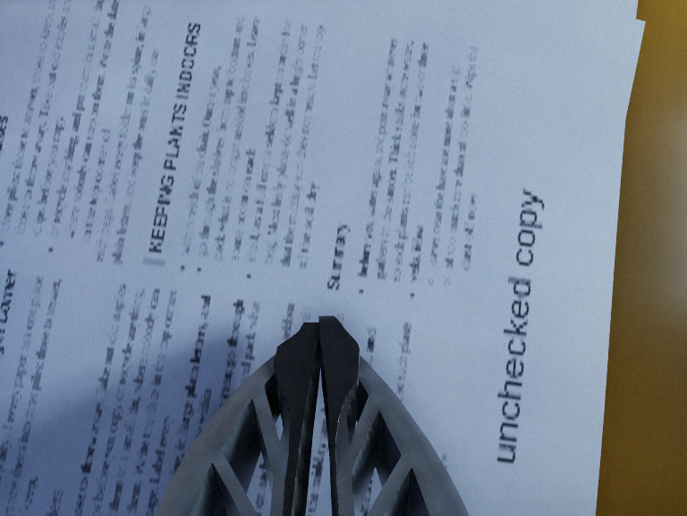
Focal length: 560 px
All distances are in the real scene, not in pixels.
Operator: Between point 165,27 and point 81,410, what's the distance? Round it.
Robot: 11 centimetres
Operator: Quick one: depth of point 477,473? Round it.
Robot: 14 centimetres
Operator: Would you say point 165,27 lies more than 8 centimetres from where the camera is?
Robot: Yep
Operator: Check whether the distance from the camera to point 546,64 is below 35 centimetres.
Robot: Yep
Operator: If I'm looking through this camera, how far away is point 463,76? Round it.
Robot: 16 centimetres
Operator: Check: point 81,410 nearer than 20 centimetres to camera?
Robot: Yep
